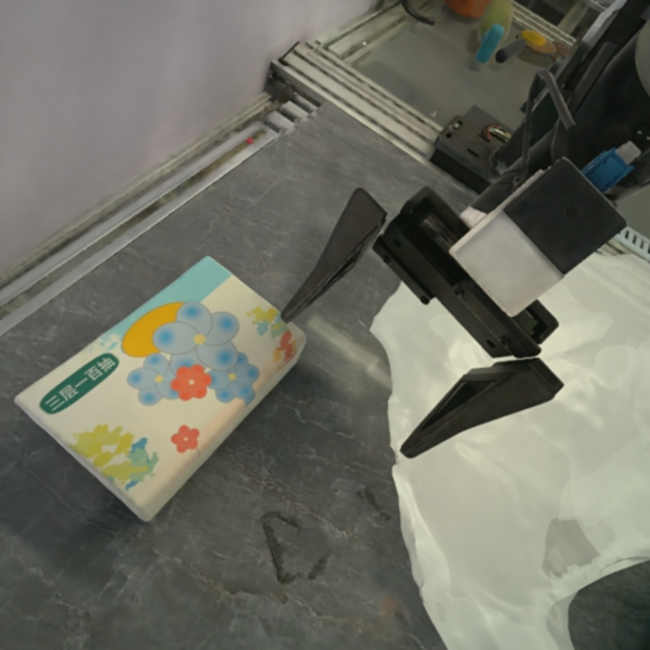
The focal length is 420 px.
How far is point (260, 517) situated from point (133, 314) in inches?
5.90

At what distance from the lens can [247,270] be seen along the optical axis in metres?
0.355

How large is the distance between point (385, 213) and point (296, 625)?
0.785 ft

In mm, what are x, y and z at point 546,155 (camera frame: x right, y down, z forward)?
(126, -96, 238)

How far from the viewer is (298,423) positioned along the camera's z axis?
30.3 centimetres

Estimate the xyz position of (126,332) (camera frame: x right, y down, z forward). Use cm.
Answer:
(-11.7, 0.4, 24.6)

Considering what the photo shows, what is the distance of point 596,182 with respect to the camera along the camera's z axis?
0.469ft

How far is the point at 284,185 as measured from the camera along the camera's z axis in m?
0.415

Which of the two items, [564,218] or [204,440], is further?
[204,440]

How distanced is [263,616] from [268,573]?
22 mm

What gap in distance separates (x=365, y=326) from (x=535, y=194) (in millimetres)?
230

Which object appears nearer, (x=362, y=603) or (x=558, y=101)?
(x=558, y=101)

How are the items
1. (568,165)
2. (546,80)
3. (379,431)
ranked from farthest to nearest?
(379,431)
(546,80)
(568,165)

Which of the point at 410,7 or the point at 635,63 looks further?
the point at 410,7

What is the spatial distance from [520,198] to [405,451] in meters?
0.141

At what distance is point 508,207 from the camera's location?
14.0cm

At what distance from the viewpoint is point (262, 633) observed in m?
0.240

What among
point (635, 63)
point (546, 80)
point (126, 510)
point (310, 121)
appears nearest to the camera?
point (635, 63)

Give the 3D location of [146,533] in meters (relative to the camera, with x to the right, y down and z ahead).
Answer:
(-0.105, 0.123, 0.248)

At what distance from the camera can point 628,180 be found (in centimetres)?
15.3

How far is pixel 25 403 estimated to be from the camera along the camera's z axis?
214 mm

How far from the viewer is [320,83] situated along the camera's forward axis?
0.523 metres

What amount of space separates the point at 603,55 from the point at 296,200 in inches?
11.00
